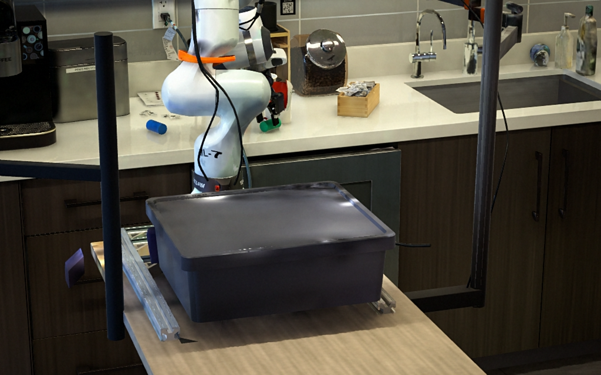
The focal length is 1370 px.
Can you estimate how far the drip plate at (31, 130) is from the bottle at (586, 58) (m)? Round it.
About 1.8 m.
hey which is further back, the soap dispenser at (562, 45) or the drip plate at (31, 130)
The soap dispenser.
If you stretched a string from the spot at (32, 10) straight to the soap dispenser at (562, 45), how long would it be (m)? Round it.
About 1.8 m.
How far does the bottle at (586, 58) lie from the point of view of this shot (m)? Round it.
About 4.5 m.
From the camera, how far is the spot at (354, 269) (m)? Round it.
About 2.8 m.
